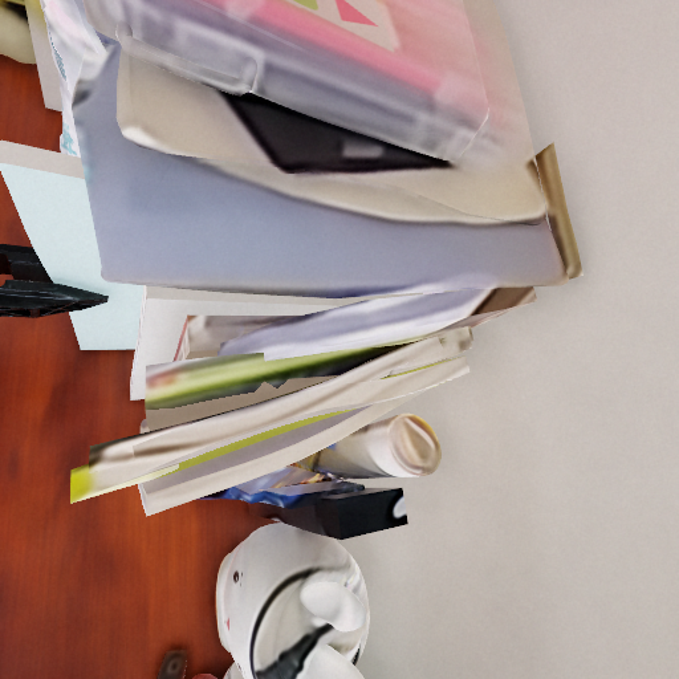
Measured from the camera, point column 249, row 53 is 5 in away.
Of point column 417, row 142 and the upright book at column 150, row 460, the lower depth value goes to the upright book at column 150, row 460.
The distance between the camera and point column 350, row 73 comes out to 5 in.
Going straight from point column 249, row 53 to the upright book at column 150, row 460 covers 6 in.
